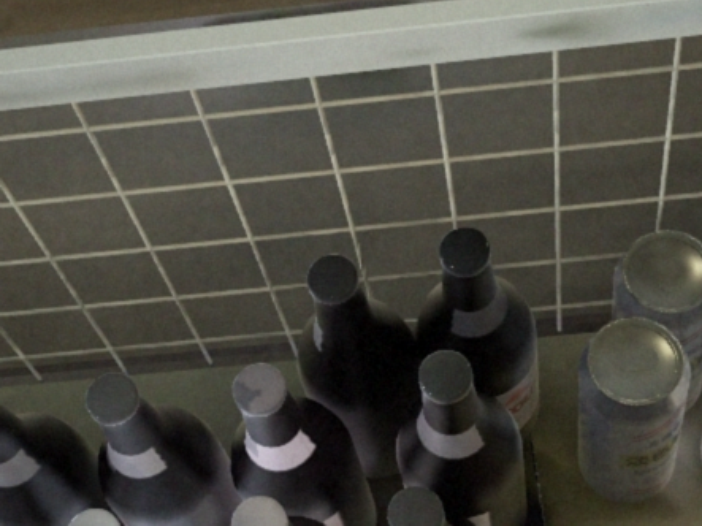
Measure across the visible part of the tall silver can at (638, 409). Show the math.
Real size ≈ 6.2 cm
Opposite edges: (578, 409), (684, 409)
Size in pixels = 684 - 578 = 106 px
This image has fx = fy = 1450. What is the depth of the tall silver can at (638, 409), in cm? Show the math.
Distance from the camera = focal length × real size / size in pixels = 1450 × 6.2 / 106 = 84.8 cm
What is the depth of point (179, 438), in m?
0.824
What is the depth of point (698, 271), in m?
0.841
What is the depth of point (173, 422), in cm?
82.7
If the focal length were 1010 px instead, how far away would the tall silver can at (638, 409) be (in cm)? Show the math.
Distance from the camera = focal length × real size / size in pixels = 1010 × 6.2 / 106 = 59.1 cm
